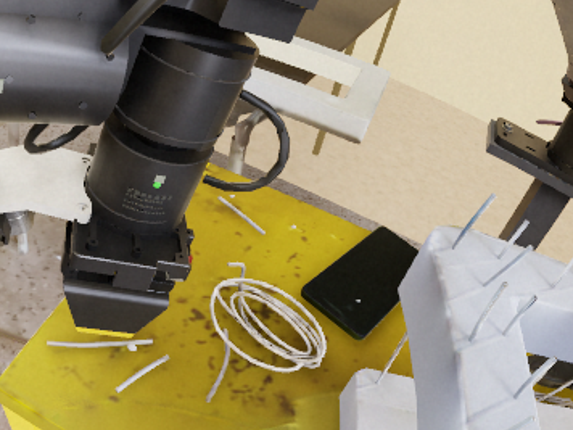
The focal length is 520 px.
Report the depth value at the spot at column 292, row 47. (in cm) Round it.
92
Which is the closer of the two, the spot at column 446, row 363 or the black phone @ column 351, row 301?
spot at column 446, row 363
Could you estimate how far the coiled white wire @ column 288, row 313 is from the camera in cm? Round it.
39
